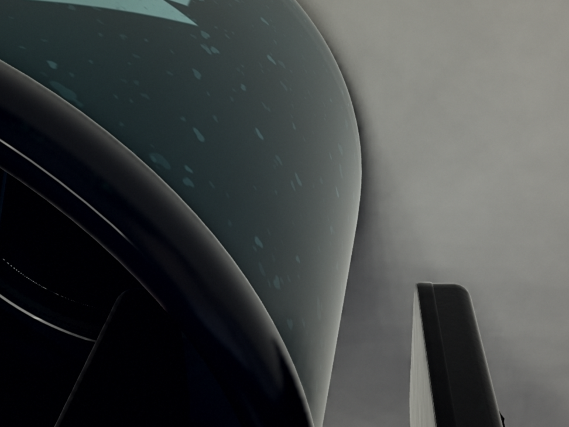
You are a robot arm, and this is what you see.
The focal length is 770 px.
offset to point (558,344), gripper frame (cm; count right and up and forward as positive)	5, -4, 6
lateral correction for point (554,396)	right
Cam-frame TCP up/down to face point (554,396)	down
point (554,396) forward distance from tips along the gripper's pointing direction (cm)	6
